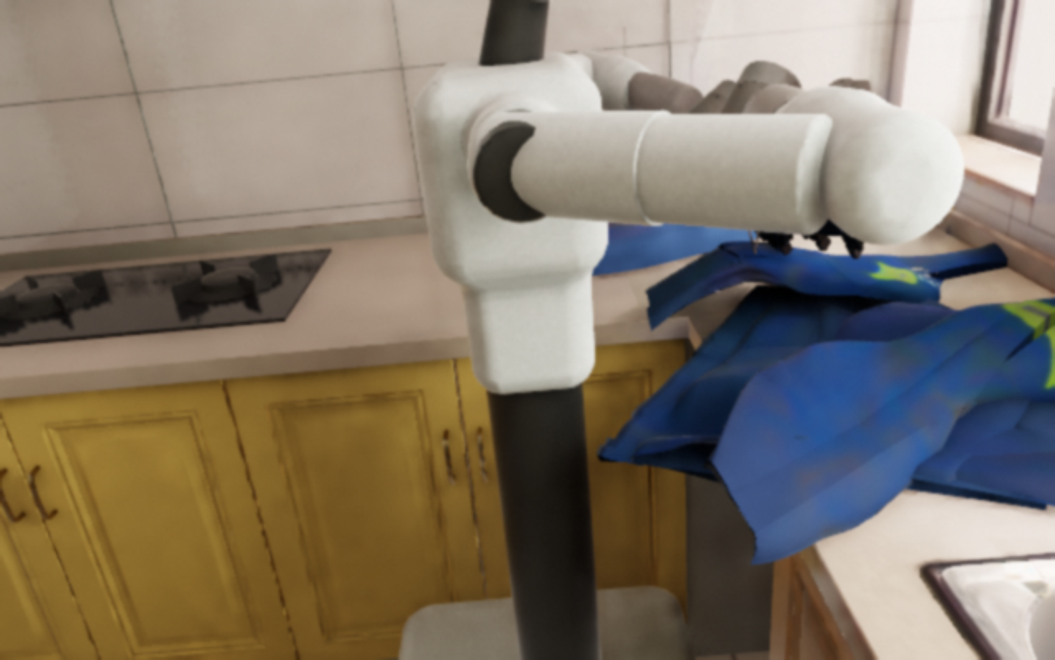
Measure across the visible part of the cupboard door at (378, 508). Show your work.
True size: about 39.8 cm
Edges: (264, 525), (472, 495)
Apparent size = sqrt((472 - 264)^2 + (525 - 495)^2) = 210 px
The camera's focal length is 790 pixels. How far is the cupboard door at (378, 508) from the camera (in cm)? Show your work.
Depth = focal length * true size / apparent size = 790 * 39.8 / 210 = 149.7 cm
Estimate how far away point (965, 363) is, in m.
0.929
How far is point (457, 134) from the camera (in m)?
0.793
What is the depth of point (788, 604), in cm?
94.2
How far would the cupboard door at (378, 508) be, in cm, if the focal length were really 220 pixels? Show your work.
Depth = focal length * true size / apparent size = 220 * 39.8 / 210 = 41.7 cm
